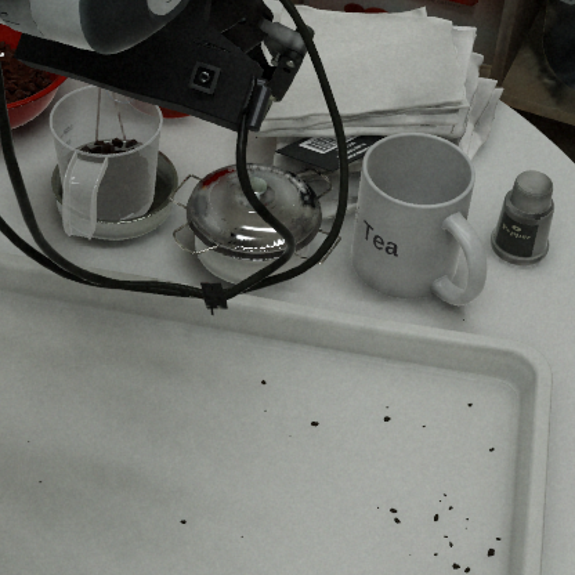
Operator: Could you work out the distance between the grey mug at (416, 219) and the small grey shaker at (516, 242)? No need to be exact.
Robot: 5in
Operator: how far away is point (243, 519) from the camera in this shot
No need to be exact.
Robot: 37in
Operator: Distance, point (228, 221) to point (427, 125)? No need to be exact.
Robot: 7in
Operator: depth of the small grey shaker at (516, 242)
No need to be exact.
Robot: 43in
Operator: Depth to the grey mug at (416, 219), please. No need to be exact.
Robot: 40in
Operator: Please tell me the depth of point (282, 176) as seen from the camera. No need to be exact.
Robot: 43in
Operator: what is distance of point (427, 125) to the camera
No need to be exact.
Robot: 44in
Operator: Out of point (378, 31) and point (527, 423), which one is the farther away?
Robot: point (378, 31)
